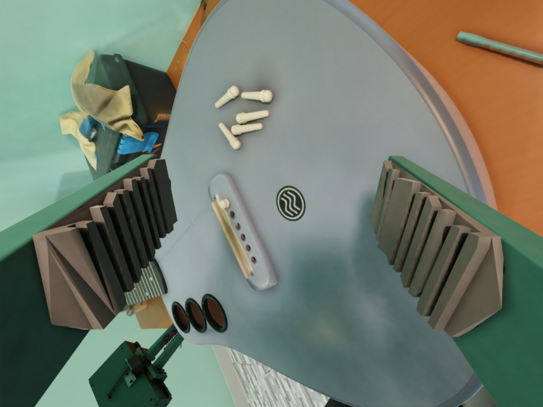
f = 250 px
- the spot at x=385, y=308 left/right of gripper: right
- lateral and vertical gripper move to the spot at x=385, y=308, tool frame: right by 68 mm, down by 90 mm
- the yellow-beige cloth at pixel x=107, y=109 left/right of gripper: left
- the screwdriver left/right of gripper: right
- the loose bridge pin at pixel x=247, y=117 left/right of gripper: left
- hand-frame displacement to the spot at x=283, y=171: right by 7 mm, down by 27 mm, forward by 91 mm
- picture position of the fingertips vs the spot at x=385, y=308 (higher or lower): higher
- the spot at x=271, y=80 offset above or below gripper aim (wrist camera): up by 30 mm
